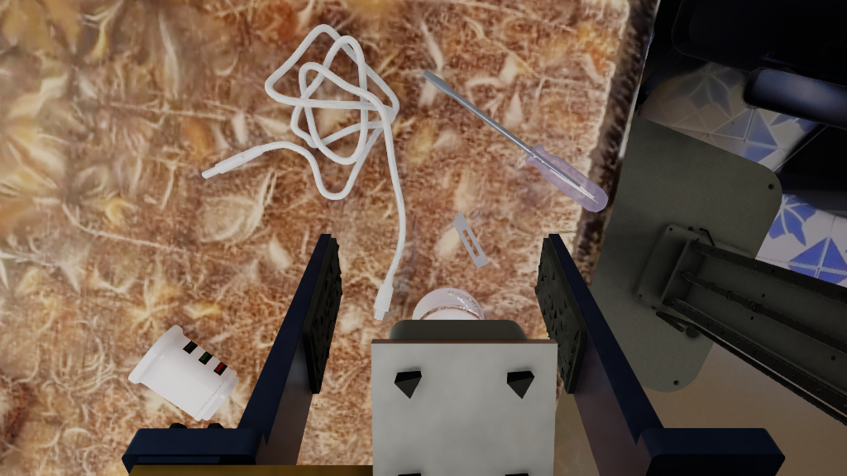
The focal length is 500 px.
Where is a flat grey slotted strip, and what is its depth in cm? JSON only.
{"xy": [462, 226], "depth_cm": 35.0}
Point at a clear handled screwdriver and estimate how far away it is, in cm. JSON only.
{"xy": [559, 169], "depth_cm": 32.9}
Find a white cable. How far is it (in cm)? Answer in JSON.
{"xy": [304, 100], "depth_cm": 29.4}
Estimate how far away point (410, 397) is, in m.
0.072
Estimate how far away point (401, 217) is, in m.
0.343
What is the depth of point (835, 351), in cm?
65.3
